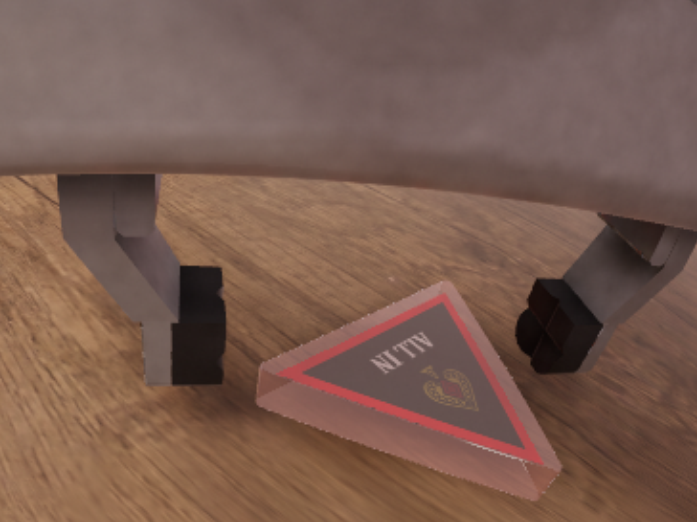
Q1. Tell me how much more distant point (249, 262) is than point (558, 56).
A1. 0.095 meters.

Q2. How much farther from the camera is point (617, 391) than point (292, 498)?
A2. 0.047 meters.

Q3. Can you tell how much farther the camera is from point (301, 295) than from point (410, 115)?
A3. 0.086 meters.

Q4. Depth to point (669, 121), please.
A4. 0.073 meters.

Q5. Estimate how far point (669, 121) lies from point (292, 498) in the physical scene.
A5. 0.094 meters.

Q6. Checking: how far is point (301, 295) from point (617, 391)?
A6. 0.098 meters.

